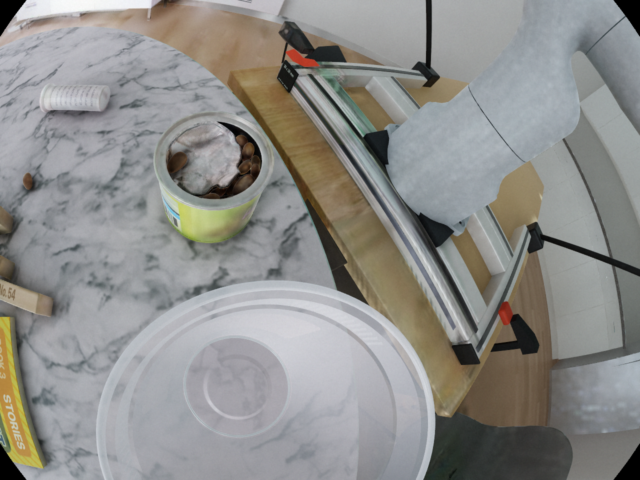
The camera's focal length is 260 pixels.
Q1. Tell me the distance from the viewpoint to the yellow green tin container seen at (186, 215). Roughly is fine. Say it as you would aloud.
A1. Sixteen centimetres.

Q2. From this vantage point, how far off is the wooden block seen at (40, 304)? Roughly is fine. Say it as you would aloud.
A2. Eleven centimetres.

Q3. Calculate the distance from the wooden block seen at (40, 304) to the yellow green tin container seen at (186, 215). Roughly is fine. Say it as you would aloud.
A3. Fourteen centimetres.

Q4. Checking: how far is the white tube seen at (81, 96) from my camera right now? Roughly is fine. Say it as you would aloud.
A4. Sixteen centimetres.

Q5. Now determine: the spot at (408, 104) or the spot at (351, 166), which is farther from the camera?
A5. The spot at (408, 104).

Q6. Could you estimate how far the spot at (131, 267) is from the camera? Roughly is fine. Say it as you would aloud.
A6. Seventeen centimetres.

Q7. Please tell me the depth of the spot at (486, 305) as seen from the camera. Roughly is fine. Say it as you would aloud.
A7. Thirty-four centimetres.

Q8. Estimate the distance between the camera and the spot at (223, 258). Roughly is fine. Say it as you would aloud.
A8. Twenty centimetres.

